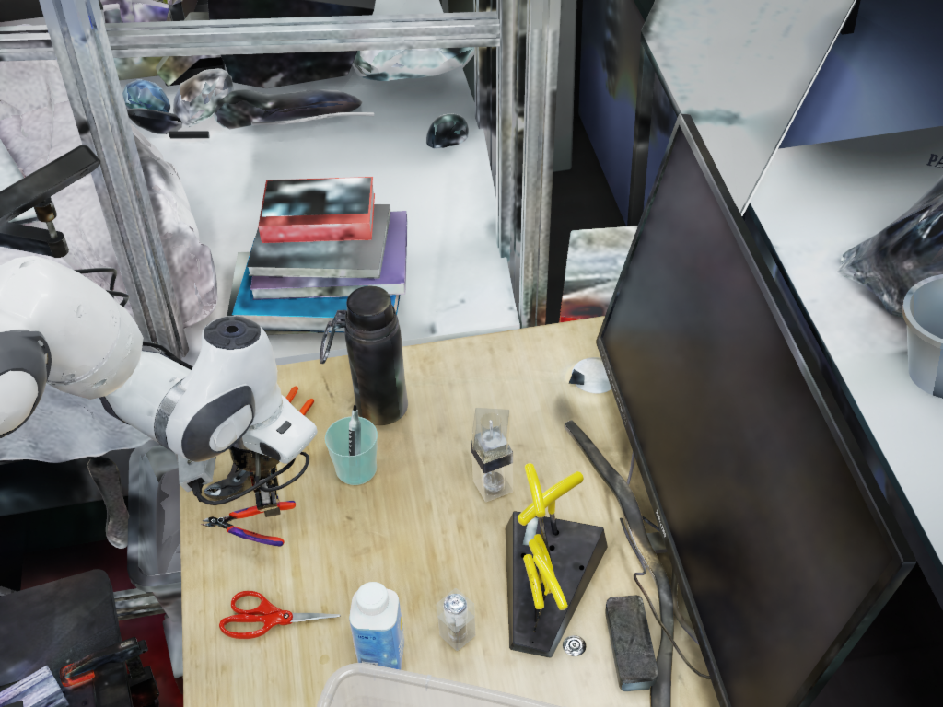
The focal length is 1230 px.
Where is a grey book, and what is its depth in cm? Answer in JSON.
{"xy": [341, 260], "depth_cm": 207.1}
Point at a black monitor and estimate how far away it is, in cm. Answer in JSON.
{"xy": [787, 538], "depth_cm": 134.2}
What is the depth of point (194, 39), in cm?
192.1
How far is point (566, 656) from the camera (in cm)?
162.2
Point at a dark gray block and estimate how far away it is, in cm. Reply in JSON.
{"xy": [624, 651], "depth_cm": 159.0}
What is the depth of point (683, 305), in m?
1.61
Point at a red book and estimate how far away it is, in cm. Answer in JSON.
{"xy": [345, 201], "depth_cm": 211.8}
